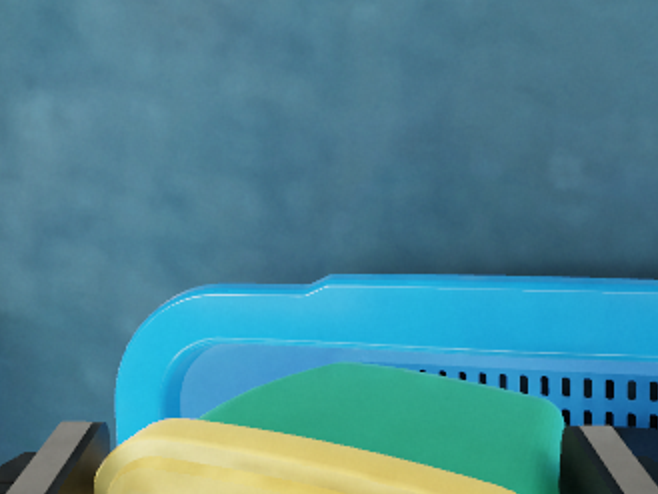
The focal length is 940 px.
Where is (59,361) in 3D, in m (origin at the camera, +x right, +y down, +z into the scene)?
(-0.120, 0.050, 0.412)

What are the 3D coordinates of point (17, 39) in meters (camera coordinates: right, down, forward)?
(-0.132, -0.088, 0.392)

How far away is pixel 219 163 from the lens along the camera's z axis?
373 millimetres

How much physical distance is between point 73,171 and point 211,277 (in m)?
0.08

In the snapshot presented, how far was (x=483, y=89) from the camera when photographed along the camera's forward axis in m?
0.34

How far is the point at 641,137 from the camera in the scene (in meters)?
0.32

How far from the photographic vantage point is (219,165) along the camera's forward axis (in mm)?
373

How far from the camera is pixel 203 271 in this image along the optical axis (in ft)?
1.26

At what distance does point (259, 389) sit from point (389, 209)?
192mm

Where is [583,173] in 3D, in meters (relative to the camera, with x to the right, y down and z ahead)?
(0.089, -0.026, 0.331)

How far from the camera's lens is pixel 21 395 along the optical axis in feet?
1.38

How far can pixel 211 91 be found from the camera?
0.37m

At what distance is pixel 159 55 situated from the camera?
374 millimetres

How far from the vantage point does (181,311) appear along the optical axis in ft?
0.89
